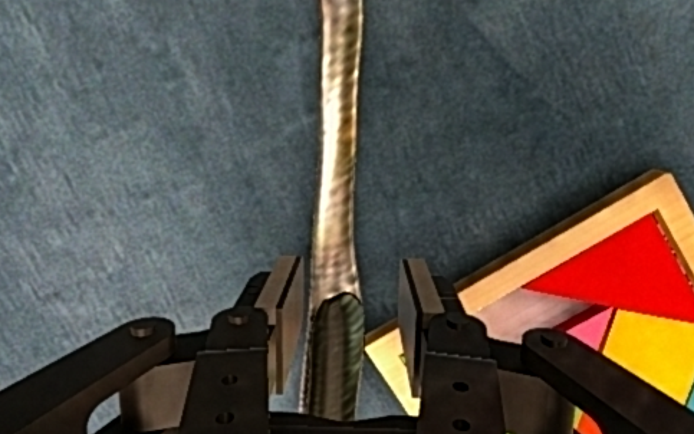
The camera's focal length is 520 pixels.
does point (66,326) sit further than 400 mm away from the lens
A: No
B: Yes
A
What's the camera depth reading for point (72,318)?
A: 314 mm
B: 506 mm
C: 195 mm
C
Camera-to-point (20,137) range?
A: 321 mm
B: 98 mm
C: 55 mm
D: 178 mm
D
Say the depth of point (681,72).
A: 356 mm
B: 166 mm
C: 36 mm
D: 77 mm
B
